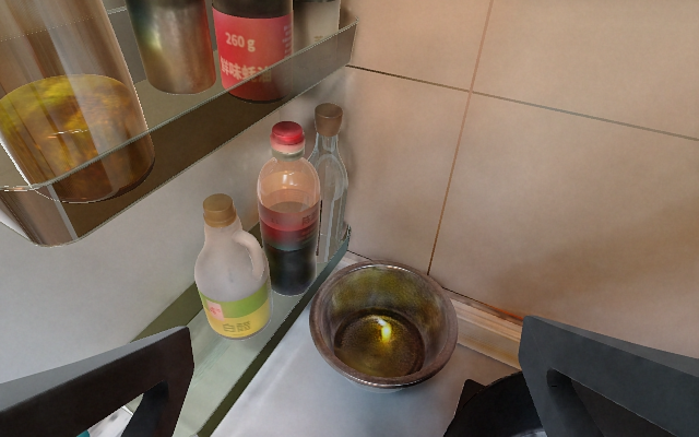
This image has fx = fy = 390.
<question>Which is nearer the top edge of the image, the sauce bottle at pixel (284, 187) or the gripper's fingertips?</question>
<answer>The sauce bottle at pixel (284, 187).</answer>
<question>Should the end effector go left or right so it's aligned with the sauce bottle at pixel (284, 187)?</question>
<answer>Left.</answer>
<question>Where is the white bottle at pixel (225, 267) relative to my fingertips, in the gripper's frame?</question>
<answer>Left 13.4 cm, down 11.0 cm, forward 28.9 cm.</answer>
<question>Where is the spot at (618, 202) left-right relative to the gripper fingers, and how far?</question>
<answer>Right 27.4 cm.</answer>
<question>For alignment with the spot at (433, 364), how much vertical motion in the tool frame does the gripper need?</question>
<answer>Down 25.0 cm.</answer>
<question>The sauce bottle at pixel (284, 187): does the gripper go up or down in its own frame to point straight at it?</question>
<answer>Down.</answer>
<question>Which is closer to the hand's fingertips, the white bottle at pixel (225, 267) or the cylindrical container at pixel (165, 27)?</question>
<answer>The cylindrical container.</answer>
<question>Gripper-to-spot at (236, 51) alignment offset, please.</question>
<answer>Left 9.0 cm, up 9.7 cm.</answer>
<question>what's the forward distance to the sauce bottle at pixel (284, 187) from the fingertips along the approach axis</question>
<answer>31.2 cm.</answer>
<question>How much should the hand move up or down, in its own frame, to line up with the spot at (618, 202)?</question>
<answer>Down 4.0 cm.</answer>
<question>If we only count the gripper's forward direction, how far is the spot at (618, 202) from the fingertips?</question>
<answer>29.5 cm.</answer>
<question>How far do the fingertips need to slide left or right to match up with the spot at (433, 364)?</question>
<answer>Right 10.1 cm.</answer>
